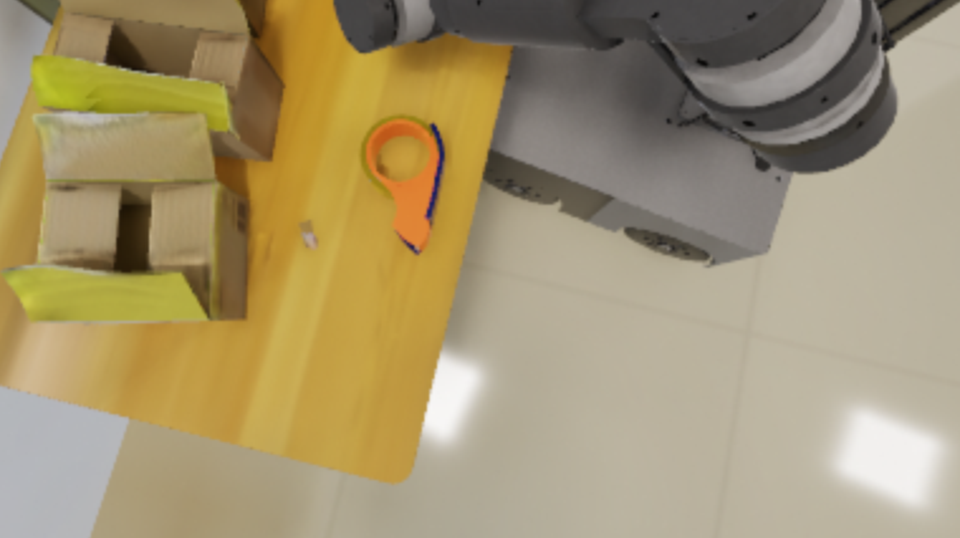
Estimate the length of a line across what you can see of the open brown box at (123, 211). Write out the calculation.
Real size ≈ 21.6 cm
Opposite edges: (122, 113), (126, 323)
Size in pixels = sqrt((126 - 122)^2 + (323 - 113)^2) = 210 px
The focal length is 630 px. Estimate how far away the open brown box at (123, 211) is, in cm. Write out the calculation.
Distance = focal length * real size / size in pixels = 630 * 21.6 / 210 = 64.8 cm
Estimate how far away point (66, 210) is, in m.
0.679
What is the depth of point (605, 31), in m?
0.372
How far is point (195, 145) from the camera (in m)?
0.661
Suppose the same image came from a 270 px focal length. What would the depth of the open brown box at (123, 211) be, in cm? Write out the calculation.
Distance = focal length * real size / size in pixels = 270 * 21.6 / 210 = 27.8 cm
